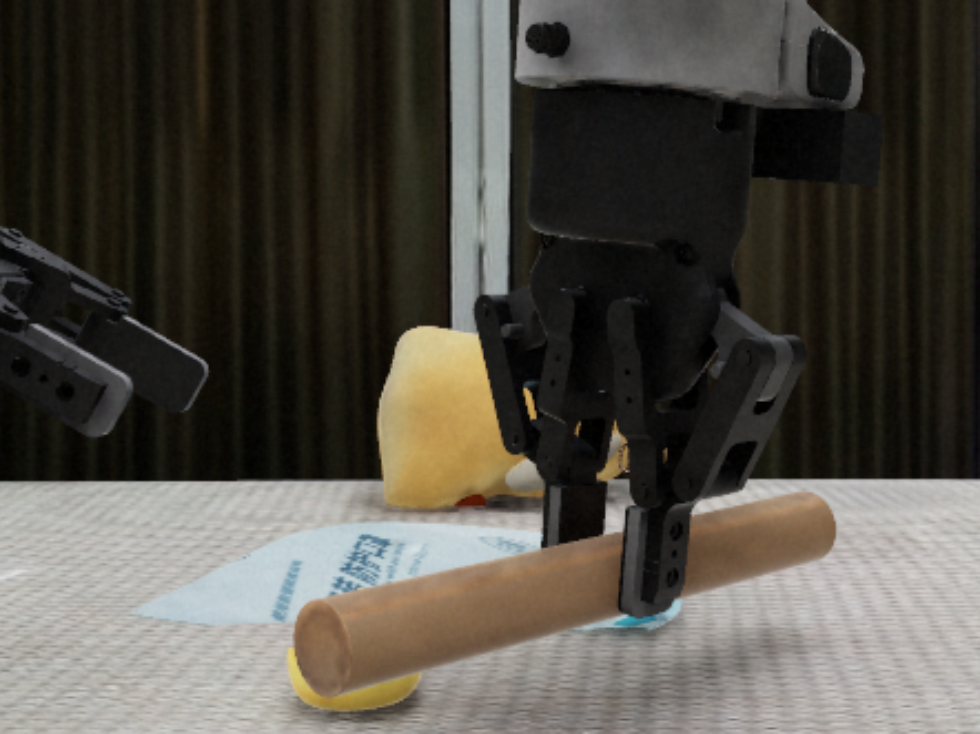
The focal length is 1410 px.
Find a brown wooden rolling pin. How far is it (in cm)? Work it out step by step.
Location: (442, 615)
Edges: (453, 567), (473, 658)
Size in pixels = sqrt((473 - 453)**2 + (658 - 567)**2) = 93 px
Physical size ~ 2.8 cm
Depth = focal length * physical size / size in pixels = 1410 * 2.8 / 93 = 42.5 cm
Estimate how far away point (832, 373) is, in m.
1.076
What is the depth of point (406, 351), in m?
0.893
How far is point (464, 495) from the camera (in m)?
0.875
